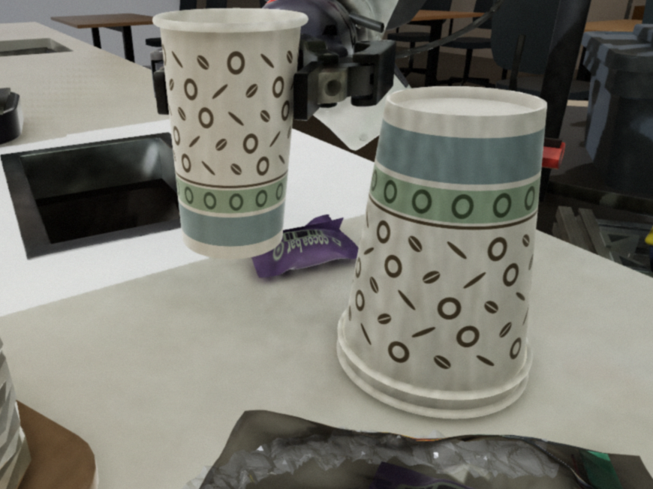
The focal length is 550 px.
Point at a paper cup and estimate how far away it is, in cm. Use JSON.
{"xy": [225, 52], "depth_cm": 23.5}
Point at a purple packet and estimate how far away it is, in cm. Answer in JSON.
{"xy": [302, 246], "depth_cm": 34.8}
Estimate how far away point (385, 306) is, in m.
0.232
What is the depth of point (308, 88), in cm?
25.9
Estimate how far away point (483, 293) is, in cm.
21.5
